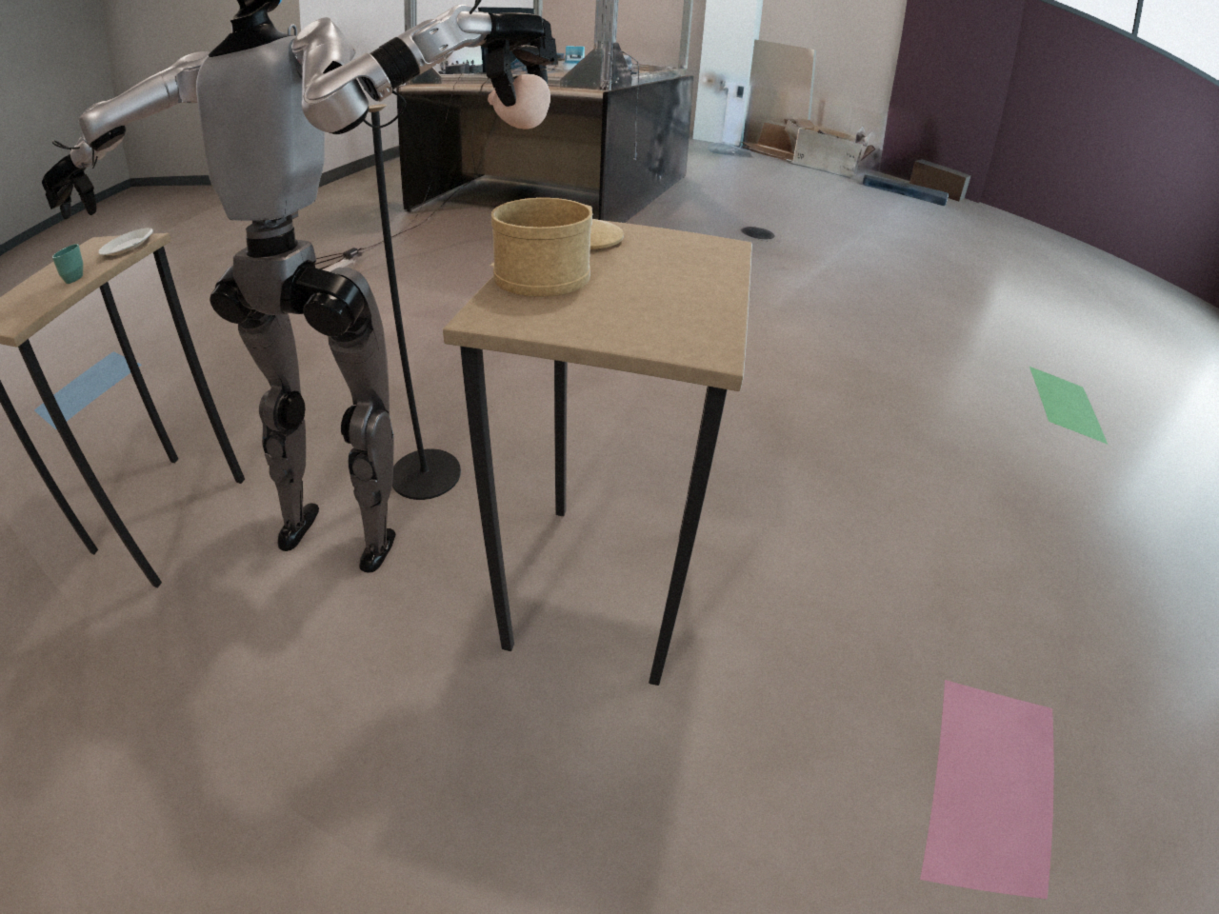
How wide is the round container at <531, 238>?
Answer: Roughly 4.9 inches.
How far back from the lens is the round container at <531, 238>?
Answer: Looks like 27.5 inches.
